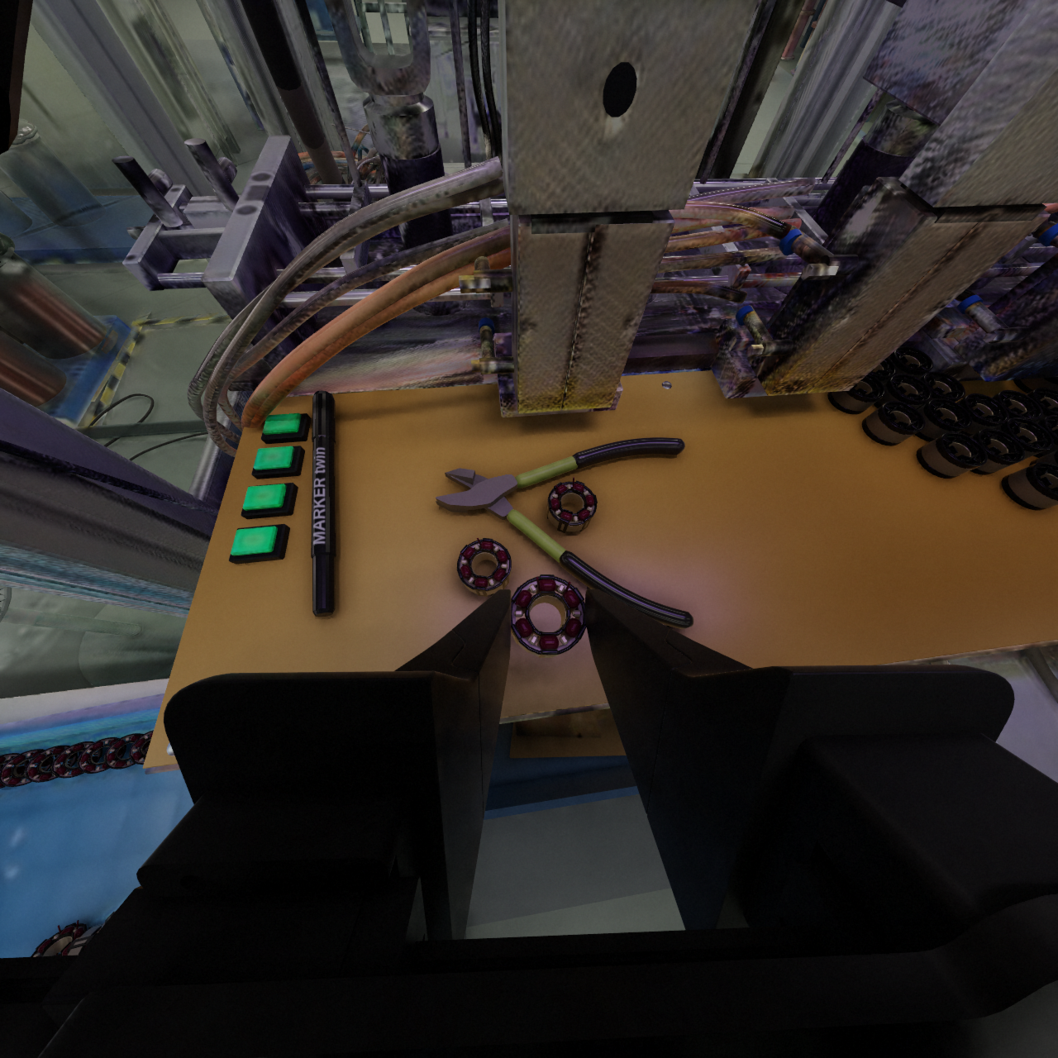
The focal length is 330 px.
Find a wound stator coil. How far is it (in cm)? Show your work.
Position in the image: (572, 629)
Opposite edges: (548, 574), (548, 657)
Span in pixels = 657 - 574 = 83 px
Real span ≈ 2.7 cm
Depth = focal length · real span / span in pixels = 330 · 2.7 / 83 = 10.7 cm
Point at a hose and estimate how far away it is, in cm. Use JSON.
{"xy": [322, 155], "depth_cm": 32.9}
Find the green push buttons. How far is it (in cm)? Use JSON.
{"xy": [270, 537], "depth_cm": 16.7}
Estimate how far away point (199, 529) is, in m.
0.312
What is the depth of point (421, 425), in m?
0.211
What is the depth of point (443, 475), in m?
0.196
